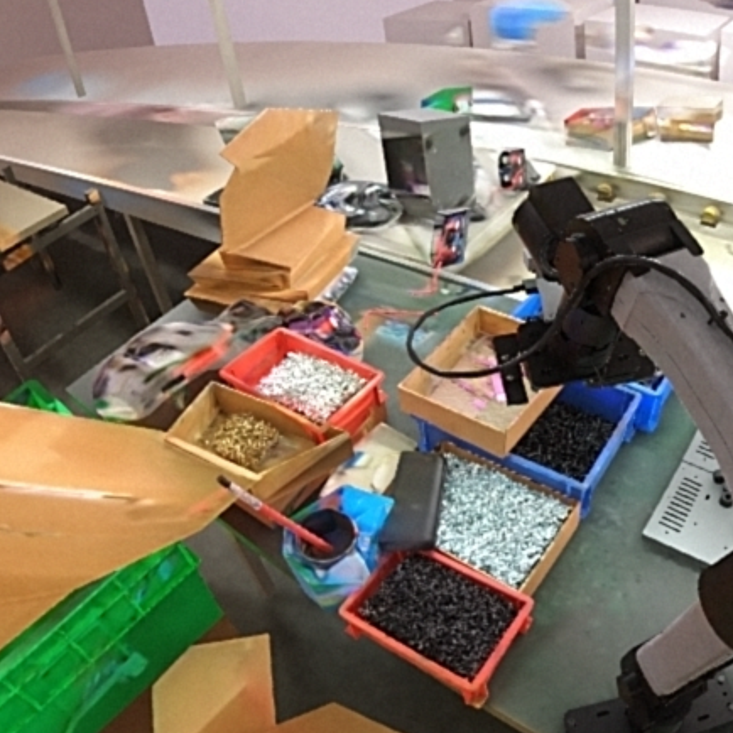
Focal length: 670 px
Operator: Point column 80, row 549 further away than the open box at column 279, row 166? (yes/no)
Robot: No.
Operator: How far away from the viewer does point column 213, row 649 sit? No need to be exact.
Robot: Looks like 3 feet.
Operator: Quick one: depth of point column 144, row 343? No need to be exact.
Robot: The depth is 4 feet.
